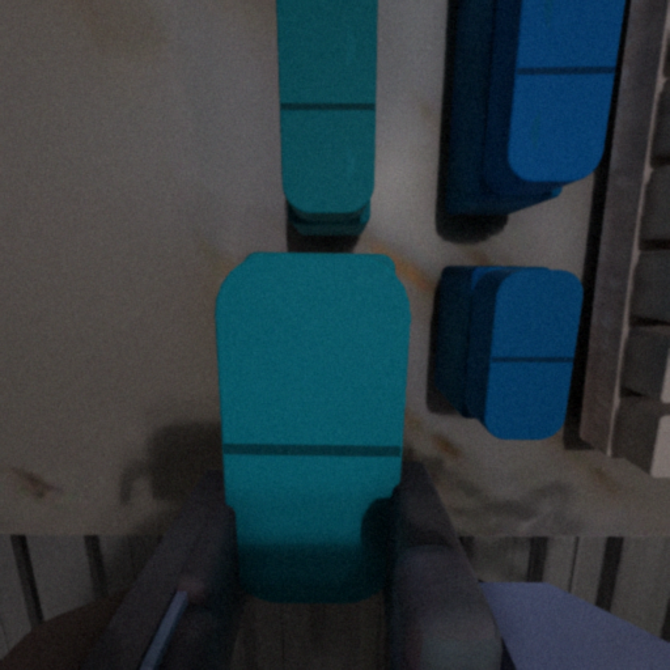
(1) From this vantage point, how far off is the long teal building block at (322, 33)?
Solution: 10 centimetres
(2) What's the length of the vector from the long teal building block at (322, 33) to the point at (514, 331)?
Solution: 11 centimetres
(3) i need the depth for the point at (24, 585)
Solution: 21 centimetres
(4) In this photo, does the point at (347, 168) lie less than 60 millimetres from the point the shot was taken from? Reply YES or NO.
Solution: NO
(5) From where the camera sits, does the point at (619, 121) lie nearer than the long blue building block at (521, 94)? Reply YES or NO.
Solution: NO
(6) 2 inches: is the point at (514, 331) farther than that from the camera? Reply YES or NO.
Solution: YES
